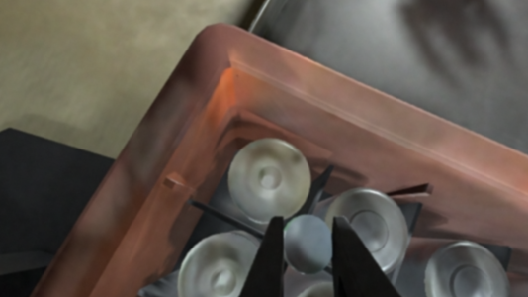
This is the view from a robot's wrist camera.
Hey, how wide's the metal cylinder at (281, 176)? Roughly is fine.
About 0.03 meters.
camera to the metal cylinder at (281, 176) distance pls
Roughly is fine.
About 0.15 meters.
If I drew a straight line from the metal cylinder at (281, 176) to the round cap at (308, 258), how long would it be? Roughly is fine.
About 0.05 meters.
